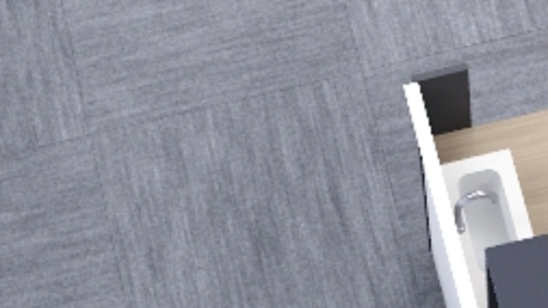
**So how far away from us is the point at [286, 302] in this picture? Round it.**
approx. 16 ft

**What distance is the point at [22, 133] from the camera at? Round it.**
approx. 17 ft

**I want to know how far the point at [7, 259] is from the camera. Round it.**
approx. 17 ft

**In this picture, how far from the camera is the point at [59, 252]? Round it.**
approx. 17 ft

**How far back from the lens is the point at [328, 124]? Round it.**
approx. 17 ft

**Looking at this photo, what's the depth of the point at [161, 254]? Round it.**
approx. 16 ft

